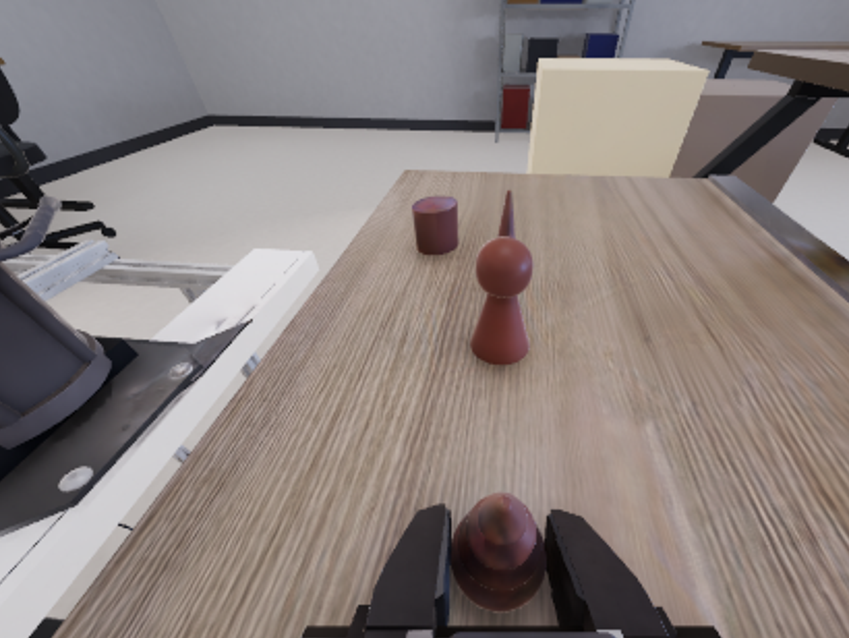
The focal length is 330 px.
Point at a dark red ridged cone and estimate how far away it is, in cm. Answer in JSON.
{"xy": [508, 556], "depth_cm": 9.4}
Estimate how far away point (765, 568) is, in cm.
13.1
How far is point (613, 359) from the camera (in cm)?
21.1
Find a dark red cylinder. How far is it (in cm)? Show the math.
Location: (440, 235)
Opposite edges: (434, 196), (437, 254)
Apparent size = √((437 - 434)² + (254 - 196)²) = 58 px
True size ≈ 4.9 cm
Distance from the camera = focal length · true size / apparent size = 330 · 4.9 / 58 = 27.9 cm
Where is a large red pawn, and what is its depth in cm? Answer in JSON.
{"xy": [502, 278], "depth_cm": 16.8}
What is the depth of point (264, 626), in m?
0.119
